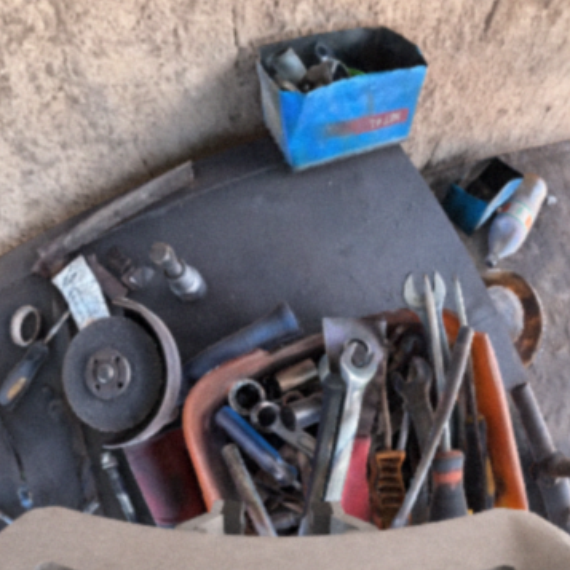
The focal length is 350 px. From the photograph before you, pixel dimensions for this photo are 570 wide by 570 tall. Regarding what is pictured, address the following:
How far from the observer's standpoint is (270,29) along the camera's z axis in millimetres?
336

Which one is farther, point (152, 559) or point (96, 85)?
point (96, 85)

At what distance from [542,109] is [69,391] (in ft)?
3.69

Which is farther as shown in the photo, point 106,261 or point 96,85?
point 106,261

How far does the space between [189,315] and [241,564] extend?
1.023 ft

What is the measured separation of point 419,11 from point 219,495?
0.61 m

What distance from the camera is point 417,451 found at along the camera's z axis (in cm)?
30.2

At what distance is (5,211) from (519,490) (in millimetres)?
695

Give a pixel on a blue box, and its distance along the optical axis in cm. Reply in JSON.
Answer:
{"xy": [324, 112], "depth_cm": 34.7}

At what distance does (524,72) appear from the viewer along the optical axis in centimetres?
53.0

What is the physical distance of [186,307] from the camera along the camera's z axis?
1.248 ft

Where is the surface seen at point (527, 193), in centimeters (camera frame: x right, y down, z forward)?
(62.8, -23.9, 74.4)

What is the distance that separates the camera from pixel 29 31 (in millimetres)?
212

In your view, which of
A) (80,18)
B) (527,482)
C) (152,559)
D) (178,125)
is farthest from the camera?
(178,125)

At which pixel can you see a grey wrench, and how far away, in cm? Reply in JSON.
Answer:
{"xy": [328, 406], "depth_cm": 27.3}

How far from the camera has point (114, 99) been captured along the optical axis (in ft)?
1.11

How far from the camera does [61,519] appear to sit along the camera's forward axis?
0.303 ft

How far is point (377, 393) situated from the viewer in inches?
11.45

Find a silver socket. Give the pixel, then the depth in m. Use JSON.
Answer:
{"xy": [184, 288], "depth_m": 0.341}

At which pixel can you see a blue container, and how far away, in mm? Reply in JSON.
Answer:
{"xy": [471, 211], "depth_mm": 729}

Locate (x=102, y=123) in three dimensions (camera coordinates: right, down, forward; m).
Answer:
(-0.222, -0.199, 0.363)
